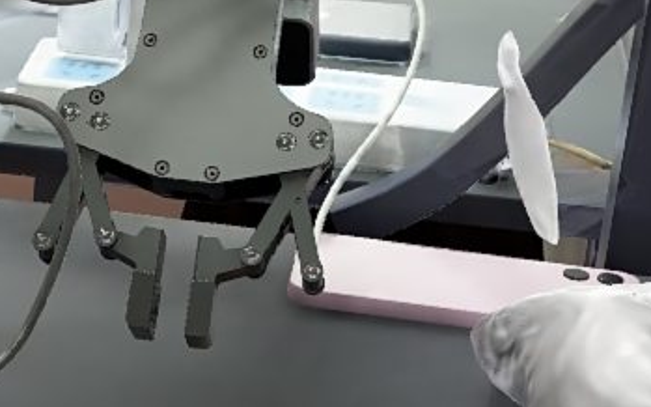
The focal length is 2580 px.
Q: which of the grey power bank at (381, 23) and the white plastic bag at (631, 383) does the camera see from farther away
Tell me briefly.
A: the grey power bank
Q: How far is point (379, 406) from where the picture was taken? Tell me briefly.
A: It's 101.2 cm away.
Q: how far is it the white plastic bag at (631, 383) to the grey power bank at (381, 23)
Tell me briefly.
A: roughly 54.9 cm
Q: Say whether point (4, 275) sits closer to the lens than point (502, 4) does. Reply YES or NO.
A: YES
Q: does the camera sit more than 200 cm from point (107, 139)
Reply YES or NO.
A: NO
Q: What depth would a depth sensor at the camera report for point (582, 342)? Tell me briefly.
A: 94.2 cm.
